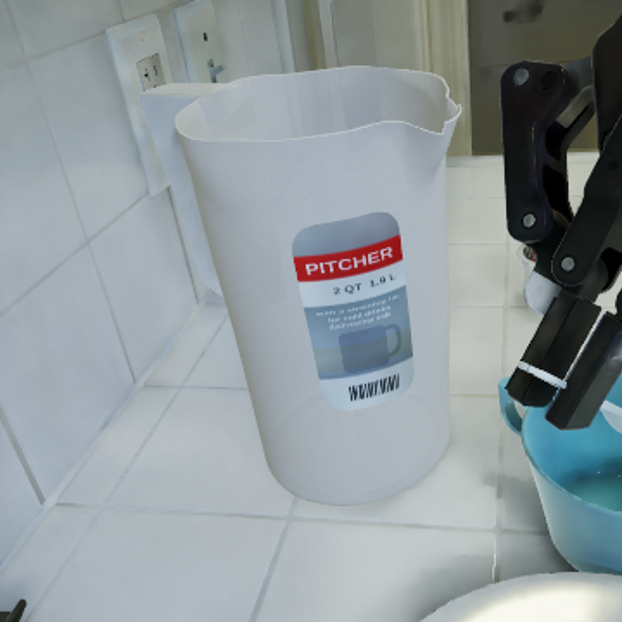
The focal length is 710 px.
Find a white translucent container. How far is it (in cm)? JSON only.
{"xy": [304, 203], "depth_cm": 29.0}
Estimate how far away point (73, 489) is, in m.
0.419
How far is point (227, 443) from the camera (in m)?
0.443
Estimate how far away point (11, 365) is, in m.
0.380
